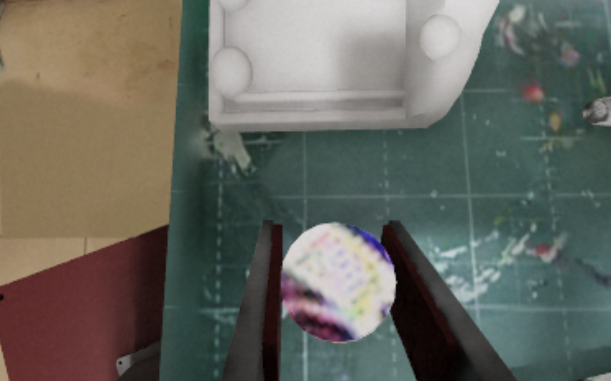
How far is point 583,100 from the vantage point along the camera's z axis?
14.1cm

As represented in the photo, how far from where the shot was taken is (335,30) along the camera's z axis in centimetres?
12.5

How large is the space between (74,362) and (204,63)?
2.173 ft

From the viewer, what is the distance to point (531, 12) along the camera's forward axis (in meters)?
0.143

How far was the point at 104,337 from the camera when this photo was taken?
0.529m

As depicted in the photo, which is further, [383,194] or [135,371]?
[135,371]

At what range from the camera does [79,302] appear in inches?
20.88

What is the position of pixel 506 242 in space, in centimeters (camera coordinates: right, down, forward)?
(8.9, 2.2, 13.4)

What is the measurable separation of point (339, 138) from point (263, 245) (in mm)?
71

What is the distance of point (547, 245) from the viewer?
5.33 inches

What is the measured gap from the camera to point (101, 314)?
20.91 inches

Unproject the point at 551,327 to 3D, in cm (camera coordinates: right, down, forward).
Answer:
(10.5, 5.9, 13.3)

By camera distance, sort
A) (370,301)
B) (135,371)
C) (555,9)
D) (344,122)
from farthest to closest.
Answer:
(135,371), (555,9), (344,122), (370,301)

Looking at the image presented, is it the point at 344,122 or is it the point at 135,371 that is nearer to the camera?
the point at 344,122

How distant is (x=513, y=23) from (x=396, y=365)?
0.168 meters

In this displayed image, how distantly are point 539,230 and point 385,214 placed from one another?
69 mm

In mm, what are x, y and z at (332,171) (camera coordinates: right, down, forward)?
(12, -9, 132)

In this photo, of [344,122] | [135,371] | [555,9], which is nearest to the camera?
[344,122]

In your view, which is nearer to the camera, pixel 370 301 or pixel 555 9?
pixel 370 301

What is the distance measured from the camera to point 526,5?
0.143 m

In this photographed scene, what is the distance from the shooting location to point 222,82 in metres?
0.113

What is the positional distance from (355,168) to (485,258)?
0.228 ft

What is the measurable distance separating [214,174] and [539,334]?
0.520ft
